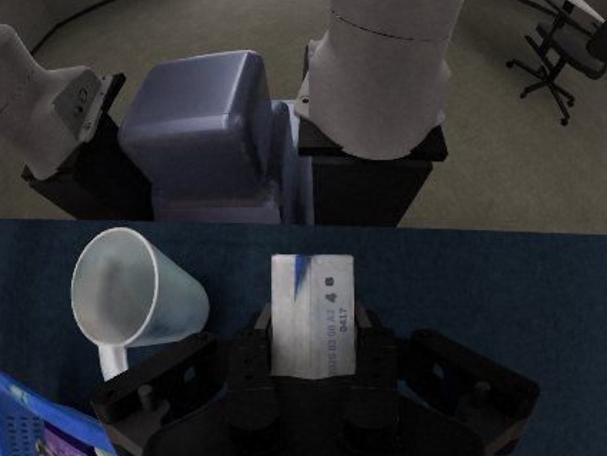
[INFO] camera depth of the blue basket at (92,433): 11.9 cm
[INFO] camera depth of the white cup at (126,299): 20.9 cm
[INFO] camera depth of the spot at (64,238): 29.0 cm
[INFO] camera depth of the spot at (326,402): 6.7 cm
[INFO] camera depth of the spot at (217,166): 38.6 cm
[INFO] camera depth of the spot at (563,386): 18.9 cm
